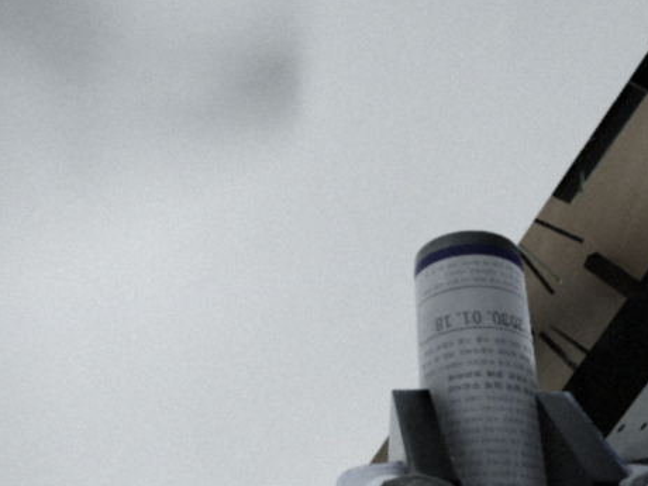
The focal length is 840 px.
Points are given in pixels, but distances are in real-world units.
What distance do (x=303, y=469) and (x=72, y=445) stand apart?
0.343 feet

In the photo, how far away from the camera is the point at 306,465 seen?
30.0 cm

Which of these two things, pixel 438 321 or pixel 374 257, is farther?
pixel 374 257

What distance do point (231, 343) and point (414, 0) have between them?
10.3cm

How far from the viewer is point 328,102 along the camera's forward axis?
0.676ft

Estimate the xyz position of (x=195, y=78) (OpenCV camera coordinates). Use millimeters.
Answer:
(-27, -35, 178)

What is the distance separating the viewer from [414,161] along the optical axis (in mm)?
240

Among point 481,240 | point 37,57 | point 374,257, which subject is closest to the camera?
point 37,57

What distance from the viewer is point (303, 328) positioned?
25.2 cm

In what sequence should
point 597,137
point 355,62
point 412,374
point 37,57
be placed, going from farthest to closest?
point 597,137 > point 412,374 > point 355,62 > point 37,57

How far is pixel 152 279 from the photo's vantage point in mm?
203

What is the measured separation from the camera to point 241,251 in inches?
8.52

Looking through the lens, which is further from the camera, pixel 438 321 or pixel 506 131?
pixel 506 131

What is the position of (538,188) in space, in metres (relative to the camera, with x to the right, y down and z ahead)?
(0.074, -0.019, 0.291)

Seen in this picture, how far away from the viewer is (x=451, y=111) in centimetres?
23.8

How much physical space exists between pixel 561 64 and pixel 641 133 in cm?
184.3

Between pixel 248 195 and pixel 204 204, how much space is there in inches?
0.49

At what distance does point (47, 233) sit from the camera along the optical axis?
0.580ft

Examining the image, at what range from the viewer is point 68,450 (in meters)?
0.22

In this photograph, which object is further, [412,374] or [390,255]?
[412,374]

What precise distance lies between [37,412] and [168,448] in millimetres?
51

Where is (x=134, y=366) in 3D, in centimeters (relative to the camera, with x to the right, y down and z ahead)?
(-4.9, 3.2, 21.6)

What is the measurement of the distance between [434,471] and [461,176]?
142mm
